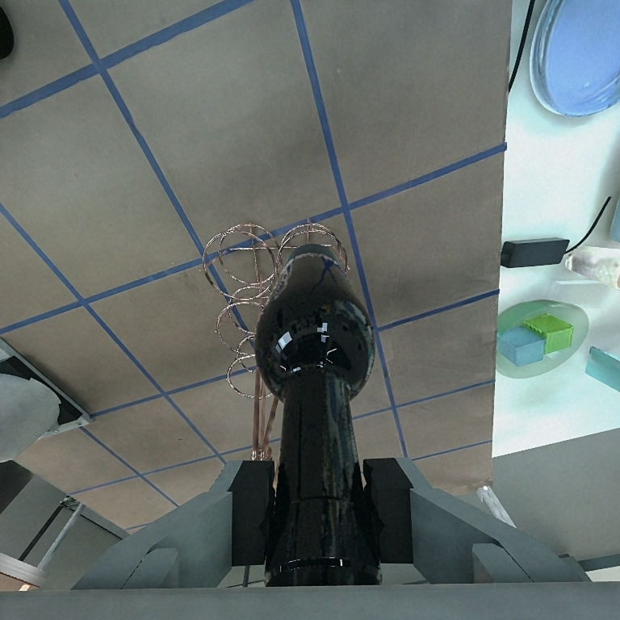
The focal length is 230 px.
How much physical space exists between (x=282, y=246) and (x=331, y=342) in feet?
0.632

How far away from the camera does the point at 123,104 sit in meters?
0.294

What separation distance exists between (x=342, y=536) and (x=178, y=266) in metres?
0.425

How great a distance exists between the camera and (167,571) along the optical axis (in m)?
0.038

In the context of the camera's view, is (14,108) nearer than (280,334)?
No

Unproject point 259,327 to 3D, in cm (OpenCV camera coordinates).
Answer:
(-2.7, 0.9, 12.5)

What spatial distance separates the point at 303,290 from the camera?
124 mm

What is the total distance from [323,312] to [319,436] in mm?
54

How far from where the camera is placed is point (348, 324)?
4.37 inches

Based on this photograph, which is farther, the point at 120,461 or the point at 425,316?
the point at 120,461

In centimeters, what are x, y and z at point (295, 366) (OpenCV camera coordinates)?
(-0.7, 2.5, 10.2)

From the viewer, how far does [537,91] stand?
35.6 centimetres

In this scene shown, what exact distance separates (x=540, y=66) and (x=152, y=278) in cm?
69.7

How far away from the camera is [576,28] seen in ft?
1.109

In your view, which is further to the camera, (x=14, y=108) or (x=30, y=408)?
(x=30, y=408)

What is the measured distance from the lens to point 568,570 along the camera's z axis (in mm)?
38

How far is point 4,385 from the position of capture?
421 mm
